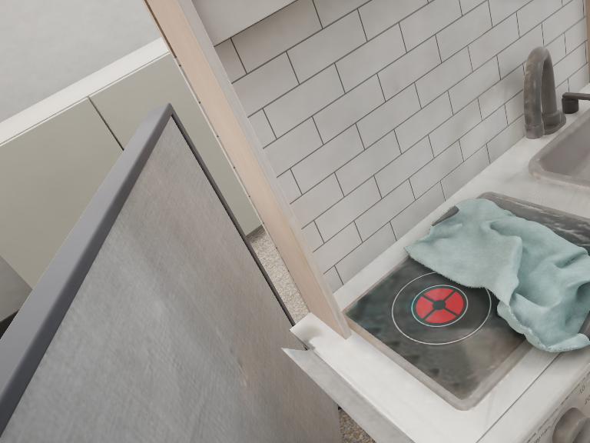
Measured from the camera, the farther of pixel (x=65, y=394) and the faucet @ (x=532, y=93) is the faucet @ (x=532, y=93).
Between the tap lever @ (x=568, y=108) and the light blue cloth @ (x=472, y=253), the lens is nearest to the light blue cloth.
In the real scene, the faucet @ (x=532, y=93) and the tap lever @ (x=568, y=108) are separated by 17.2 cm, point to point.
